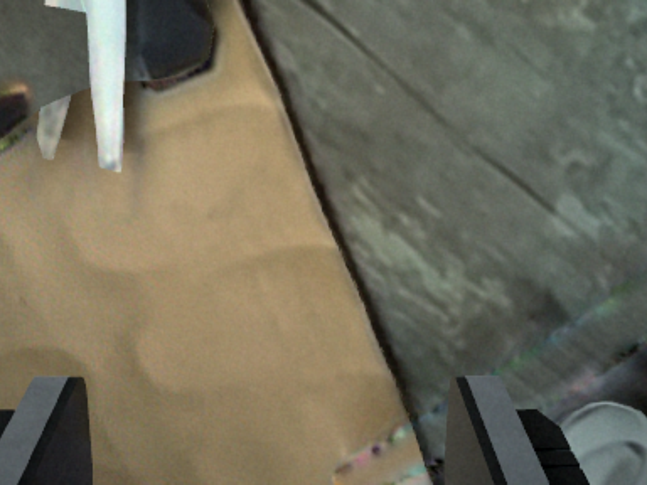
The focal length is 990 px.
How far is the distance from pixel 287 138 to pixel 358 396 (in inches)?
3.08

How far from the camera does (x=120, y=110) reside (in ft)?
0.792

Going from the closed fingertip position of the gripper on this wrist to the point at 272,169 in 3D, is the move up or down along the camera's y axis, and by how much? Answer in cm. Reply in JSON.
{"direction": "up", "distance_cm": 4.9}

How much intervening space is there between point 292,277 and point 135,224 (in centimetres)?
4.4

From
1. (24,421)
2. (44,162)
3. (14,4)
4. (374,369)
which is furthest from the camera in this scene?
(374,369)

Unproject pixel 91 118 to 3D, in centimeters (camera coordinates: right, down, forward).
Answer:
(-5.9, -3.2, 25.0)

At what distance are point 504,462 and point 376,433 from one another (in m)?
0.166

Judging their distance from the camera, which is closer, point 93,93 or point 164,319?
point 93,93

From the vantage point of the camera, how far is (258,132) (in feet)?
0.827

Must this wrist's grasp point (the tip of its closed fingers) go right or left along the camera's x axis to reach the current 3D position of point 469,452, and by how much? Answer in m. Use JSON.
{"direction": "right", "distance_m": 0.028}

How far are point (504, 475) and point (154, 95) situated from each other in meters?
0.157

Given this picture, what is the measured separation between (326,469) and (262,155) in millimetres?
97

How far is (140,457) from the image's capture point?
0.289 m

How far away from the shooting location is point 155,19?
9.27 inches

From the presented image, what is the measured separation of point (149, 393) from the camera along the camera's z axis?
281mm

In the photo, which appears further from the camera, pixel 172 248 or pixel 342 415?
pixel 342 415

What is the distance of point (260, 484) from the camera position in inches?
11.53

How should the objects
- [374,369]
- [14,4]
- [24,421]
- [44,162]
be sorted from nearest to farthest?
[24,421]
[14,4]
[44,162]
[374,369]

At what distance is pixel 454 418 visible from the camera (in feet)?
0.476

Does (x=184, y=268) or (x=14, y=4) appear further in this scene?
(x=184, y=268)

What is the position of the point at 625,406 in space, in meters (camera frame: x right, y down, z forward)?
(0.084, 0.045, 0.277)

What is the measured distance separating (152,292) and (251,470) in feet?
0.208

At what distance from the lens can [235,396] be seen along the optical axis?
28.1cm

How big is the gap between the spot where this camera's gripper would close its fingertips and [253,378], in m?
0.132

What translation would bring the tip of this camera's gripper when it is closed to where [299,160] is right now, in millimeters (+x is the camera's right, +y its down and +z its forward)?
(2, -51, 108)

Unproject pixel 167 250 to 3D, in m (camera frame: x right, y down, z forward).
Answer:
(-0.042, 0.002, 0.264)

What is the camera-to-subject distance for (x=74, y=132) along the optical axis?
0.825 feet
